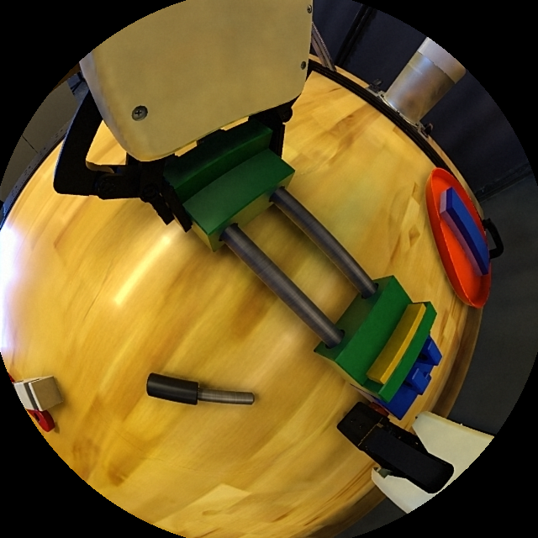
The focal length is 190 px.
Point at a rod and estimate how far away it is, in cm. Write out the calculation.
Pixel: (239, 242)
Opposite edges: (274, 293), (289, 278)
Span in the image = sqrt((289 - 274)^2 + (293 - 278)^2) = 21 px
True span ≈ 1.4 cm
Depth = focal length * true span / span in the image = 190 * 1.4 / 21 = 12.7 cm
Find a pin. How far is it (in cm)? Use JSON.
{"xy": [166, 390], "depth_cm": 9.7}
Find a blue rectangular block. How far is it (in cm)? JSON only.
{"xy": [456, 224], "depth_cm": 19.0}
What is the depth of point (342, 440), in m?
0.127
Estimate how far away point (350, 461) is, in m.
0.121
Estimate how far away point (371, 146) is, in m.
0.206
